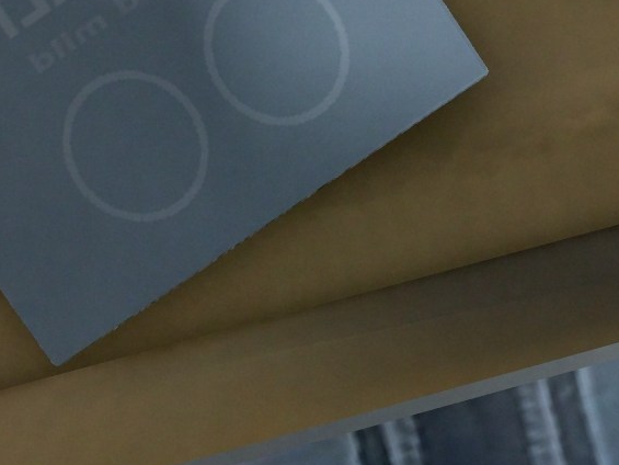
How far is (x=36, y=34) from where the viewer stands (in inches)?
4.12

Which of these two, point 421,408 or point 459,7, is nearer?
point 421,408

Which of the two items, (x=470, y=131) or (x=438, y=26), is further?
(x=470, y=131)

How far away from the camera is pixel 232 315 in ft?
0.415

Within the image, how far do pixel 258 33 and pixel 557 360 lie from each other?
0.050 metres

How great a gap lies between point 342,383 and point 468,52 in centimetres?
4.2

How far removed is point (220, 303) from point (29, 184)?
3.3 centimetres

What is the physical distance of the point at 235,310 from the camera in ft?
0.415

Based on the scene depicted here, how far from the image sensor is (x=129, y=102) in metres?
0.105

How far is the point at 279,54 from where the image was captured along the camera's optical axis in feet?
0.344

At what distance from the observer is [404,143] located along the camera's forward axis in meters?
0.125

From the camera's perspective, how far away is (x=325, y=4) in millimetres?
104

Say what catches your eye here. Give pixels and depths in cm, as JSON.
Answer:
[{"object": "small grey blue carton", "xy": [117, 89], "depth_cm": 10.5}]

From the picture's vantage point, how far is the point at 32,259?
10.7 cm

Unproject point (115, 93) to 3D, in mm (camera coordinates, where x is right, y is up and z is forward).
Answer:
(-23, 17, 105)

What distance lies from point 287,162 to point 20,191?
3.2cm

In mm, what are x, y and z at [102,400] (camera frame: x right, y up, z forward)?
(-26, -21, 111)
